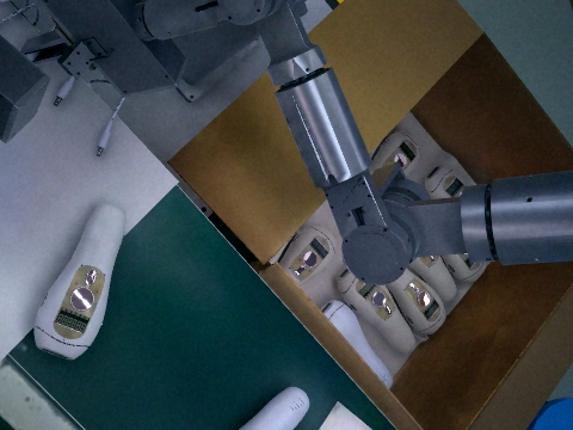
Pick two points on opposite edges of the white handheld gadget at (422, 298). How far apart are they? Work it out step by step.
Real size ≈ 7.0 cm
Edges: (403, 313), (434, 290)
Apparent size = √((434 - 403)² + (313 - 290)²) = 39 px
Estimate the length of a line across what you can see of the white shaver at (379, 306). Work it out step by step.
Real size ≈ 5.9 cm
Edges: (367, 319), (391, 295)
Apparent size = √((391 - 367)² + (319 - 295)²) = 34 px
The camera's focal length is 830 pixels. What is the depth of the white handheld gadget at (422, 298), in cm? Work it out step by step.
Distance from the camera = focal length × real size / apparent size = 830 × 7.0 / 39 = 149.0 cm
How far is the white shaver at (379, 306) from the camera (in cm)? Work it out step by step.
Distance from the camera = focal length × real size / apparent size = 830 × 5.9 / 34 = 144.0 cm
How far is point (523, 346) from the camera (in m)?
1.266
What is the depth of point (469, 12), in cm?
225.5
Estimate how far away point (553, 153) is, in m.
1.376
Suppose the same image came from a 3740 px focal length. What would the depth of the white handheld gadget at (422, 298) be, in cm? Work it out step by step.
Distance from the camera = focal length × real size / apparent size = 3740 × 7.0 / 39 = 671.3 cm
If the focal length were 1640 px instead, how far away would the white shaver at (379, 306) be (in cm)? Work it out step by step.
Distance from the camera = focal length × real size / apparent size = 1640 × 5.9 / 34 = 284.6 cm
